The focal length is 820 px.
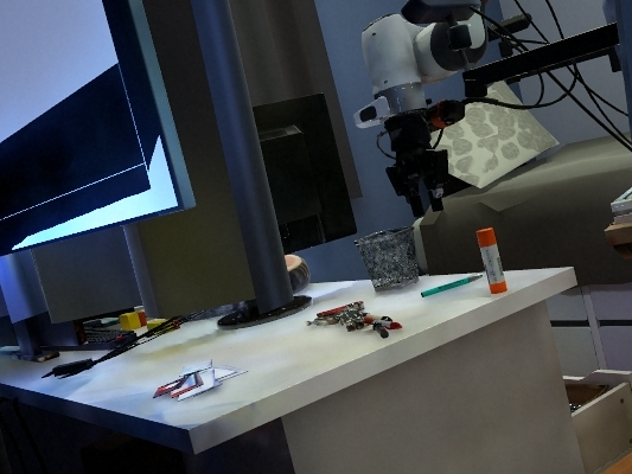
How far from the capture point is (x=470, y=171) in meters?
3.336

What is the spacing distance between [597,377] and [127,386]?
935 mm

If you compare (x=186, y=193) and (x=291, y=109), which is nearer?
(x=186, y=193)

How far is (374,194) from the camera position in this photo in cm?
340.6

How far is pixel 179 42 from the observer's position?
98.8cm

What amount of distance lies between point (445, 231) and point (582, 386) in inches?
63.55

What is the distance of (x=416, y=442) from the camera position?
1.255 metres

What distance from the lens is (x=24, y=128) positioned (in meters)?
1.165

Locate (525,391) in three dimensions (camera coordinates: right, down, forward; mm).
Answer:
(357, 263, 1408)

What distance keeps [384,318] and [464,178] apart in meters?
2.084

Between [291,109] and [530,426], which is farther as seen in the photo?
[291,109]

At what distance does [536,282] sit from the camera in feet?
4.431

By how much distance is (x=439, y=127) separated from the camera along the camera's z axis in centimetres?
151.5

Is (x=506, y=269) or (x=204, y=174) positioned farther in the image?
(x=506, y=269)

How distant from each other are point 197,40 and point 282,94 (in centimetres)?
204.7

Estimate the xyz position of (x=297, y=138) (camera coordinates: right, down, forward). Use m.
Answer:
(-0.041, -0.211, 1.755)

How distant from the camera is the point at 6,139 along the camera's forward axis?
123.8cm
